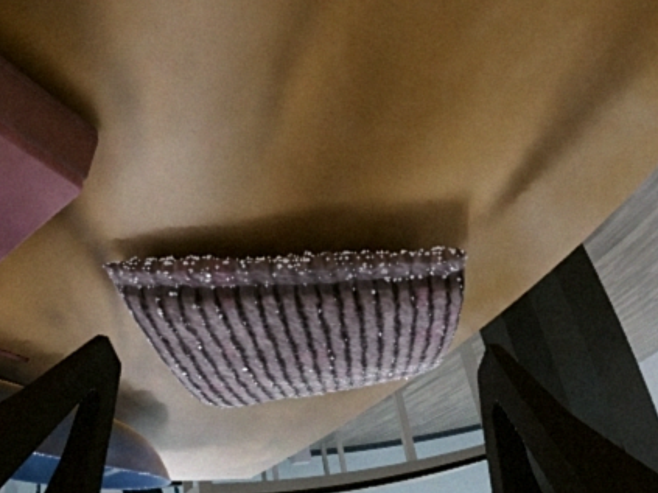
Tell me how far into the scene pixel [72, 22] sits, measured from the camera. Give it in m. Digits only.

0.057

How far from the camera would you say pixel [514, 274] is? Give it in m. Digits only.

0.158

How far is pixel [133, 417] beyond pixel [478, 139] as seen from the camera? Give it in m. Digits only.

0.160

